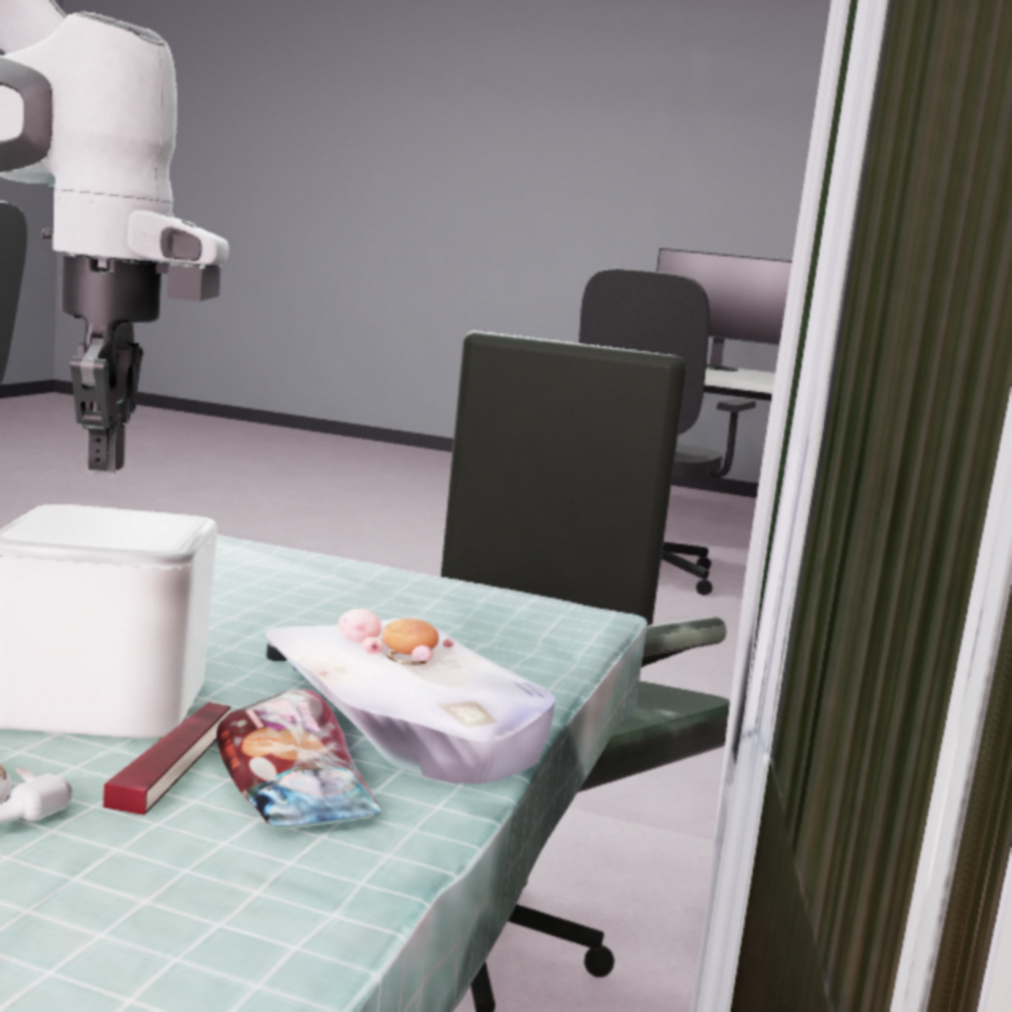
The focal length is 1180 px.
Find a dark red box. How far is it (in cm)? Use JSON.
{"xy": [132, 786], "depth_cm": 76.8}
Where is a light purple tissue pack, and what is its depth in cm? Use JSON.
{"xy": [467, 713], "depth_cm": 87.6}
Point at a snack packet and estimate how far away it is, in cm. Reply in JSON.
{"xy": [277, 739], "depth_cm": 85.1}
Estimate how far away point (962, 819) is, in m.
0.894
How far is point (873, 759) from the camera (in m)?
1.095
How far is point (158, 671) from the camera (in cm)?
86.9
